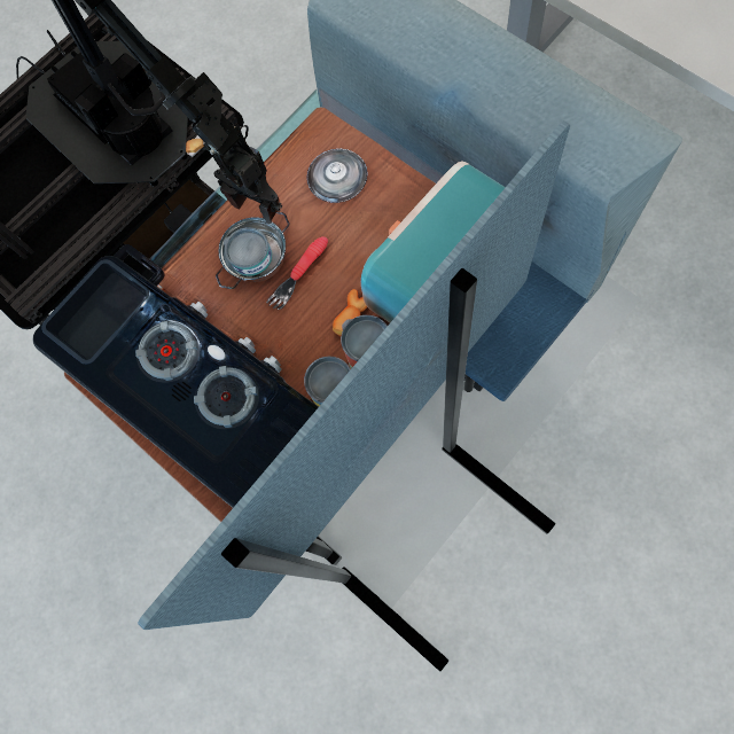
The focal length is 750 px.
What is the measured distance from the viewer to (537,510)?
164.4 cm

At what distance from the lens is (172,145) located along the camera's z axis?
3.873 ft

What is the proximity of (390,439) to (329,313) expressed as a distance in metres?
0.208

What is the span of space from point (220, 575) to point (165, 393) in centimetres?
33.0

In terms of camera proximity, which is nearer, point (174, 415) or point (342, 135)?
point (174, 415)

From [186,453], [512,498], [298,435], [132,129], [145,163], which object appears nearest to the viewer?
[298,435]

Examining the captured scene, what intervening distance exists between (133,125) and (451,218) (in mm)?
497

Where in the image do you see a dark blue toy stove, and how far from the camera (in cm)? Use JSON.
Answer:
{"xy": [246, 400], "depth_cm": 102.8}

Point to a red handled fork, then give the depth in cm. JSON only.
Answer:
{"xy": [286, 289], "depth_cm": 111.3}

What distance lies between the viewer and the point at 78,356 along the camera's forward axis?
3.504 ft

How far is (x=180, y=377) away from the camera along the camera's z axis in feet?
3.439

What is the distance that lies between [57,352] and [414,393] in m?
0.513

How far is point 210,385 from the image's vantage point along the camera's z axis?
3.409 ft

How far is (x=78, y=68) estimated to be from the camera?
117.3 centimetres

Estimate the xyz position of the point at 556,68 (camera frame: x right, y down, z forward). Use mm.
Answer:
(268, -421, 1056)

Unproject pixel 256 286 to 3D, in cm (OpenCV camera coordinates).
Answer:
(-16.6, -12.1, 112.4)

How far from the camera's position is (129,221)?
3.883 ft

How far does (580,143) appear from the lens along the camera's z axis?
1051 millimetres

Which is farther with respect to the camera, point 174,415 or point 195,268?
point 195,268

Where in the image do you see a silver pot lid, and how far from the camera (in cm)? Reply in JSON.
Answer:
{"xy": [333, 179], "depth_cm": 114.9}
